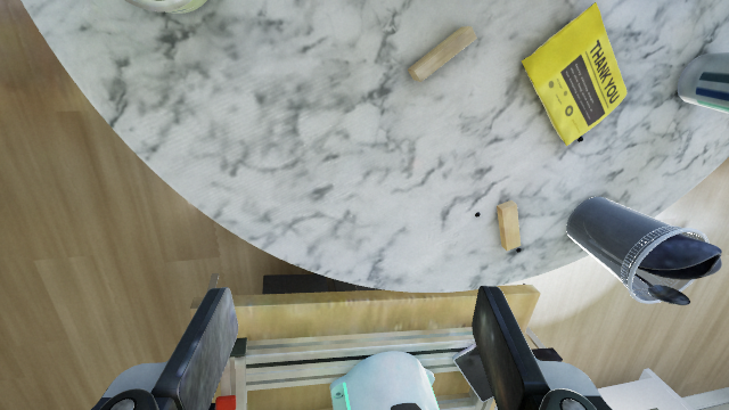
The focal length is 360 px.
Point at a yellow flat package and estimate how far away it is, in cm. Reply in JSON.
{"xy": [586, 68], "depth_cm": 43.5}
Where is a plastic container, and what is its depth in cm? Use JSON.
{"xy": [628, 232], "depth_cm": 46.2}
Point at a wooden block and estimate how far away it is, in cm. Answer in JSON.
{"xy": [428, 64], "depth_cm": 38.6}
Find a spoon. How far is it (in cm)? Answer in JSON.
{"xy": [666, 292], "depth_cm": 47.6}
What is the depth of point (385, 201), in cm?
47.6
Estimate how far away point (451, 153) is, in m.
0.466
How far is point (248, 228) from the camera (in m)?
0.451
